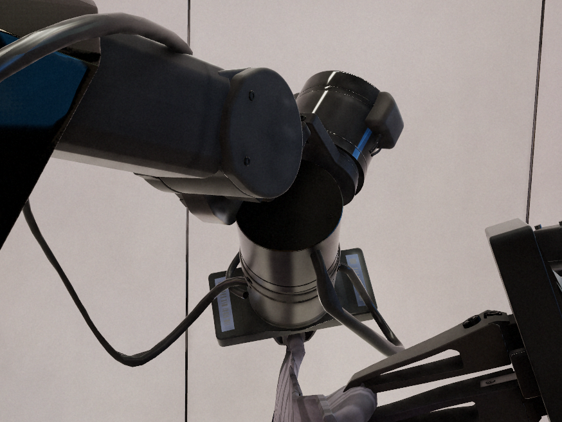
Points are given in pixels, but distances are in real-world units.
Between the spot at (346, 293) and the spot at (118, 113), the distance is 10 inches.
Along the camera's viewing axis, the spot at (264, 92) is 12 inches out.
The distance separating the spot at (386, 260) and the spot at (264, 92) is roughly 21 inches.
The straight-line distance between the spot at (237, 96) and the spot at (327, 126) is 4 inches.
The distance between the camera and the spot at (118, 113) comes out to 9 inches.
